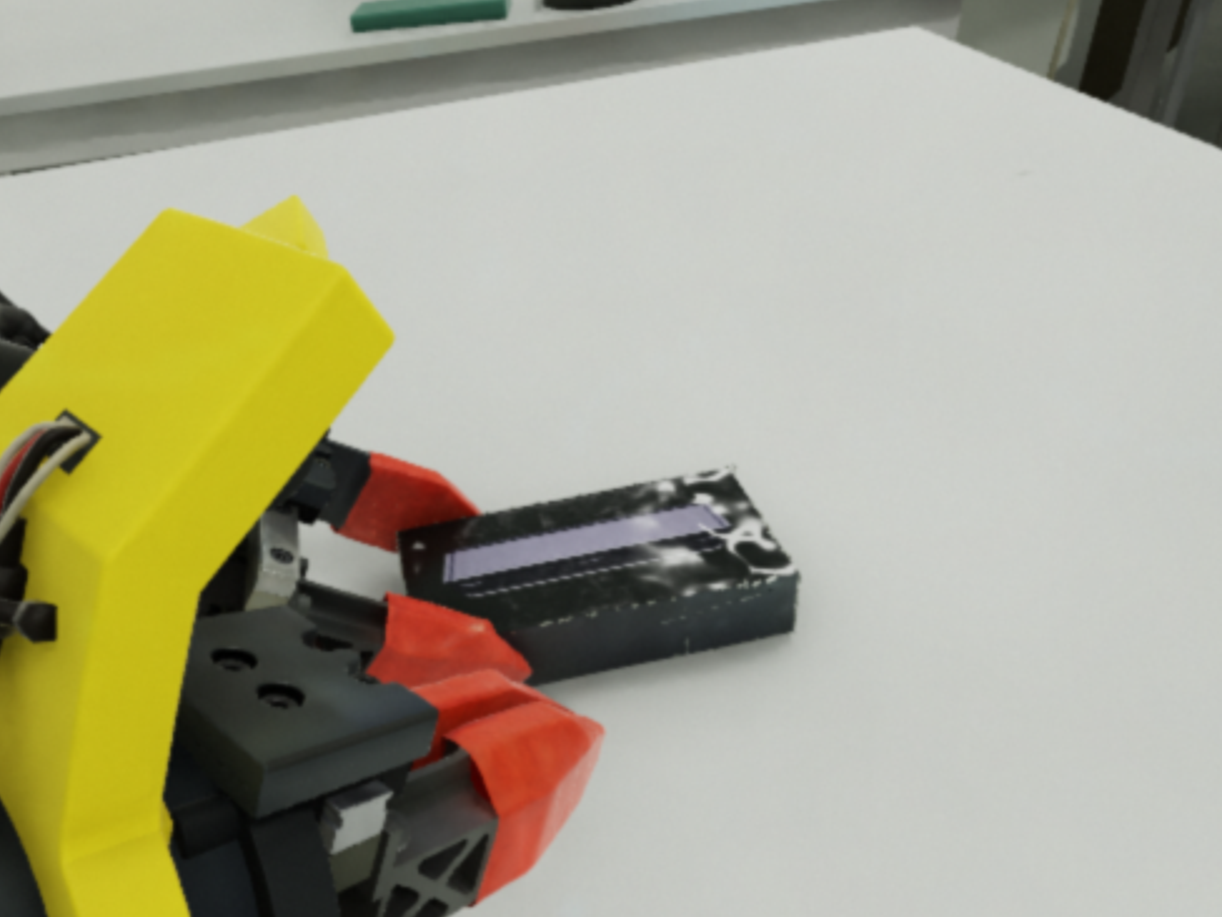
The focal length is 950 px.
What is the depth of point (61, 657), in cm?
8.8
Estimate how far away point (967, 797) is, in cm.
24.0
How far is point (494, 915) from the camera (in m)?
0.229
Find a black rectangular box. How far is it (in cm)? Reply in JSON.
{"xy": [604, 610], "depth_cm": 26.9}
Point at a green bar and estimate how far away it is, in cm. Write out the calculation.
Pixel: (464, 3)
Edge pixels: (350, 19), (510, 1)
Size in pixels = √((510 - 350)² + (19 - 1)²) = 161 px
True size ≈ 14.2 cm
Distance from the camera = focal length × true size / size in pixels = 950 × 14.2 / 161 = 83.8 cm
